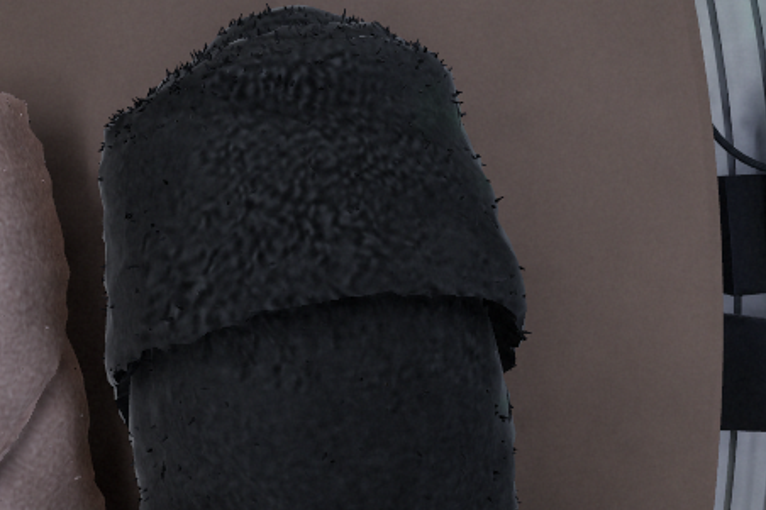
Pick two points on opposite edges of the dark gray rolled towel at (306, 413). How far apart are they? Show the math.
Physical size: about 6.7 cm
Edges: (122, 418), (511, 408)
Size in the image = sqrt((511 - 122)^2 + (418 - 408)^2) = 389 px
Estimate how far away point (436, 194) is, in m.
0.102
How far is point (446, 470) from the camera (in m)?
0.105
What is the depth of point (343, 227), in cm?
9.7
